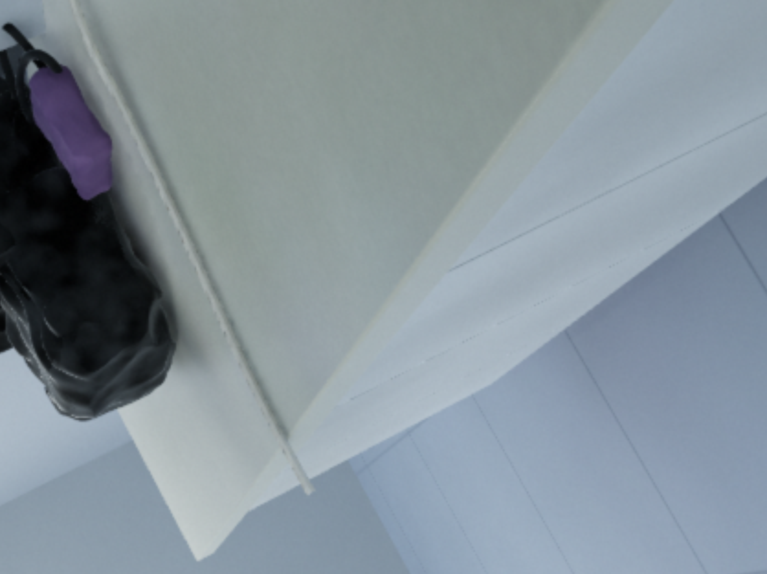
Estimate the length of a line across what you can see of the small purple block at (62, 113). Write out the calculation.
Physical span ≈ 13.6 cm
Edges: (36, 69), (108, 188)
Apparent span = √((108 − 36)² + (188 − 69)²) = 139 px
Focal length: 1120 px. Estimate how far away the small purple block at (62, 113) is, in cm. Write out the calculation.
Depth = focal length × physical span / apparent span = 1120 × 13.6 / 139 = 109.6 cm
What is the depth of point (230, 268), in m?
0.935
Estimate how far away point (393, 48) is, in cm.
49.2
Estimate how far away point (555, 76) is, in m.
0.394
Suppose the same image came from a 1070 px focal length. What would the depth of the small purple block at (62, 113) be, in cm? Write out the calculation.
Depth = focal length × physical span / apparent span = 1070 × 13.6 / 139 = 104.7 cm
